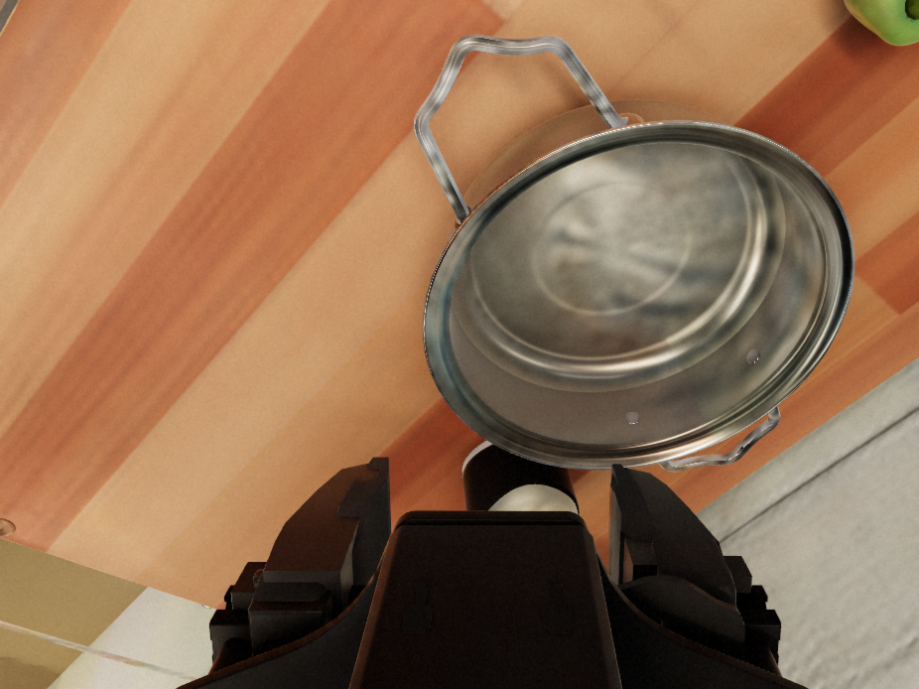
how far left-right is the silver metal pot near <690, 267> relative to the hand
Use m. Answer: Right: 0.051 metres
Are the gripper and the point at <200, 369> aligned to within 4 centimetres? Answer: No
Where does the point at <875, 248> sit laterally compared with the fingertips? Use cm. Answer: Right: 10.3 centimetres
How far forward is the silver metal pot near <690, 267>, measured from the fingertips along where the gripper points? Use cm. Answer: 3.5 centimetres
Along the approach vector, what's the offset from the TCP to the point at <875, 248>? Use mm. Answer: 40 millimetres
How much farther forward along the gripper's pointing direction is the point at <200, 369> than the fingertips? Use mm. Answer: 30 millimetres
